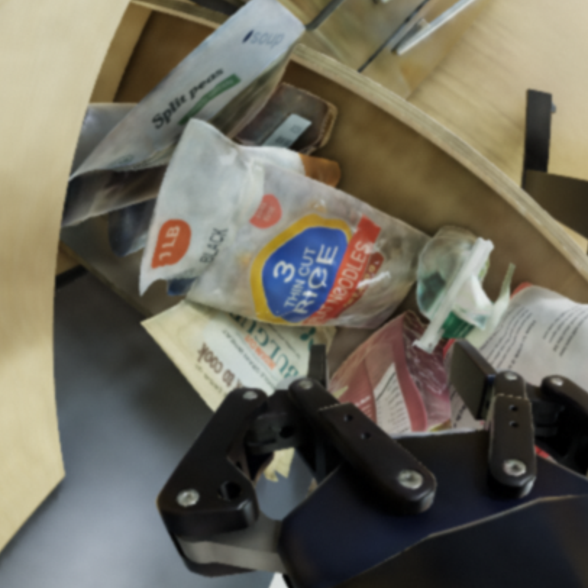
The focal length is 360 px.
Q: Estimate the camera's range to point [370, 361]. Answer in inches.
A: 13.8 in
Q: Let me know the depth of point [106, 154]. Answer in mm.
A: 201 mm
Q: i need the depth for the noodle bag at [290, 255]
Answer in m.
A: 0.287 m
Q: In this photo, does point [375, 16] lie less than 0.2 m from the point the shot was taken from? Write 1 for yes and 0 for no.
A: 0
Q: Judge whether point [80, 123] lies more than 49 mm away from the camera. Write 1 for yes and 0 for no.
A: 1
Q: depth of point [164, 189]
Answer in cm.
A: 21.7 cm
